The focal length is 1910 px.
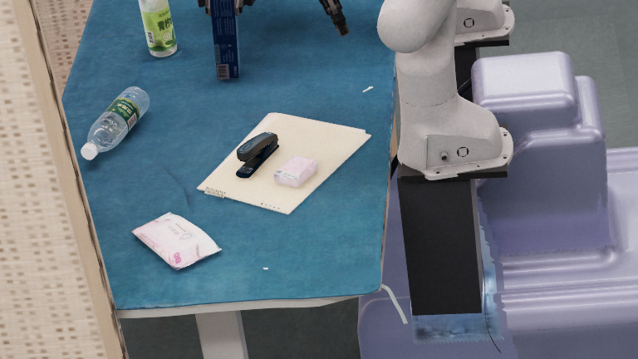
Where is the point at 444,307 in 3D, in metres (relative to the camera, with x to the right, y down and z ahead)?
(0.251, 0.256, 3.825)

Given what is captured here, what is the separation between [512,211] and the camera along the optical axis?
390.0cm

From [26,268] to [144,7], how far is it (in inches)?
36.52

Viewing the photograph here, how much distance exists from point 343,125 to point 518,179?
371mm

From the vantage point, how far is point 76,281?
335.4cm

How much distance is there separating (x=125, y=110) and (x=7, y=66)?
76.3 cm

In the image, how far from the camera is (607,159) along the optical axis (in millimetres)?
4238

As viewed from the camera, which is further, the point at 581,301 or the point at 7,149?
the point at 581,301

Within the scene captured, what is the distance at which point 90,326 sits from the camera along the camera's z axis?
3.406 m

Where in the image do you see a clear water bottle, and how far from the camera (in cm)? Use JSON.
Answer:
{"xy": [105, 135], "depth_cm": 382.2}

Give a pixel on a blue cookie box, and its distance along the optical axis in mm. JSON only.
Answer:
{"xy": [228, 39], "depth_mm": 3985}

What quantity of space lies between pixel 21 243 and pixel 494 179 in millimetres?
1034

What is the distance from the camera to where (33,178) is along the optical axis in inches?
127.66

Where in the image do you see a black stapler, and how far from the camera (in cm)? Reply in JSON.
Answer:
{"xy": [257, 153], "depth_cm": 373.4}

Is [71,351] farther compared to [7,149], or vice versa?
[71,351]

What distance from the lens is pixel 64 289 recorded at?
11.039 ft

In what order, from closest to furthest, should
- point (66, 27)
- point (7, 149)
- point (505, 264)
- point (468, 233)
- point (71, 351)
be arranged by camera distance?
point (7, 149)
point (71, 351)
point (468, 233)
point (505, 264)
point (66, 27)

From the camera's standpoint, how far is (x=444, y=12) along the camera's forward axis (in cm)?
344.3

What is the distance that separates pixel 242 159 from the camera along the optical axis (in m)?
3.695

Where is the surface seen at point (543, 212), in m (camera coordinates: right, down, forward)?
(0.459, 0.067, 3.898)
